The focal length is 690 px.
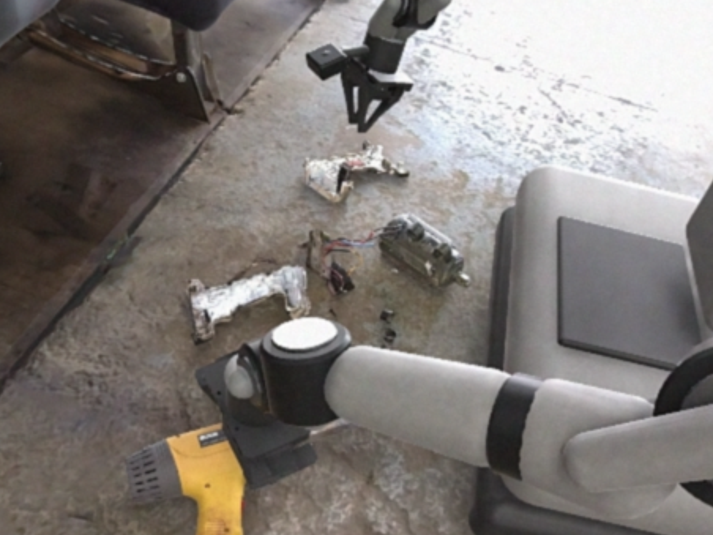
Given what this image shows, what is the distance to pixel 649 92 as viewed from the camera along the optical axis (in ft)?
4.88

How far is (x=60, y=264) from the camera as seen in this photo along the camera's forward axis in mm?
910

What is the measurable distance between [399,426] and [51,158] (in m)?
0.81

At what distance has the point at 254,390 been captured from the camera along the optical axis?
0.53m

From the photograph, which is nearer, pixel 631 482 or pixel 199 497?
pixel 631 482

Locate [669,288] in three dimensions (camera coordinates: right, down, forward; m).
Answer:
(0.334, 0.022, 0.716)

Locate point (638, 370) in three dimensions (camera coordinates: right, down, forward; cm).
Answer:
(26.7, 9.7, 63.6)

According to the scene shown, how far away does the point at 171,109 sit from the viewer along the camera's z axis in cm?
118.3

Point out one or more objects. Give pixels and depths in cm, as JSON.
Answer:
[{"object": "yellow heat gun", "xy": [213, 482], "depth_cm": 67.6}, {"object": "silver housing", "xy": [242, 291], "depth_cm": 90.0}]

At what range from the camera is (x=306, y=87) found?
1305mm

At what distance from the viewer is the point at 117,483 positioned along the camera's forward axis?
0.71 m

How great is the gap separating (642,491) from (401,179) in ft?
2.73

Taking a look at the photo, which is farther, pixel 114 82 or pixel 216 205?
pixel 114 82

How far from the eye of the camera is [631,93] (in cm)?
147.0

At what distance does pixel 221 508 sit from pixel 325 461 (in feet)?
0.43

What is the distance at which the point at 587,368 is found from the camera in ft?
2.07

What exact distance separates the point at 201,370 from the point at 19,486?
0.21m
